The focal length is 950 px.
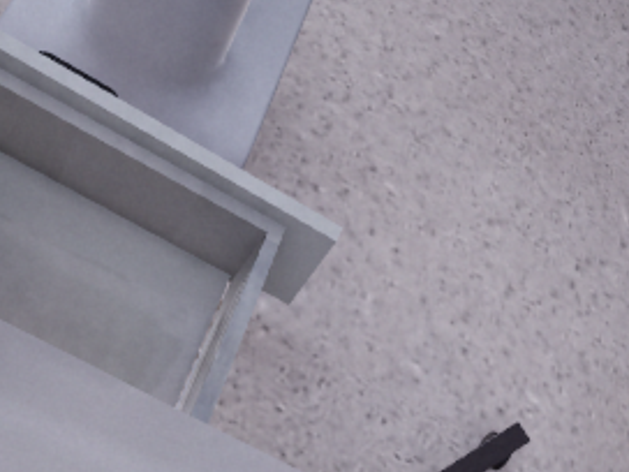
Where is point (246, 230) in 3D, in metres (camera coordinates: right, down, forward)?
(-0.066, -0.006, 0.954)

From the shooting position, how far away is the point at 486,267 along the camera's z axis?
5.573 ft

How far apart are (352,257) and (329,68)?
405mm

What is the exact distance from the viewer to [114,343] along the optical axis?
93.4 cm

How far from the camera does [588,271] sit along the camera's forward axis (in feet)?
5.905

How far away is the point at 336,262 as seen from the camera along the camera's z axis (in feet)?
5.144

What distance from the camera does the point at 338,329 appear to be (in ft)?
4.938

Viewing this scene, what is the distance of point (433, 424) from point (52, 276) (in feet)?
2.456

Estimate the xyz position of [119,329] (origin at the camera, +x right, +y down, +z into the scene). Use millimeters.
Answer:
(-189, 91, 943)

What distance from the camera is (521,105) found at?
77.26 inches

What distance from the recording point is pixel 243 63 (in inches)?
51.45

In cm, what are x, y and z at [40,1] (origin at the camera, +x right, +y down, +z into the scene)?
(-34.2, -29.6, 122.1)

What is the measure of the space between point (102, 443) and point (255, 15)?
3.482 feet

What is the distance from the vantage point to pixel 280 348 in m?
1.446

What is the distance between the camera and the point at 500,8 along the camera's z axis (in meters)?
2.098
